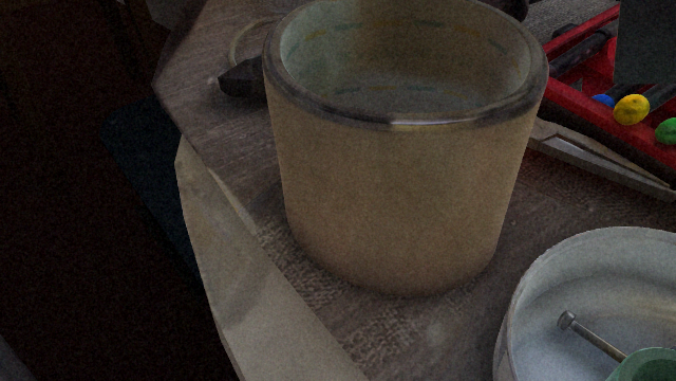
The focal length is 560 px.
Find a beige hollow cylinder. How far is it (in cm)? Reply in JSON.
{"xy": [447, 131], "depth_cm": 14.5}
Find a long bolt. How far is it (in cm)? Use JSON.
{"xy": [582, 330], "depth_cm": 18.2}
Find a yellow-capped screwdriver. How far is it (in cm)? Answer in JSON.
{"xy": [634, 105], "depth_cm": 23.1}
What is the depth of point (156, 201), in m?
0.896
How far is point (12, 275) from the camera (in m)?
1.121
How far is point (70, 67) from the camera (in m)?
1.632
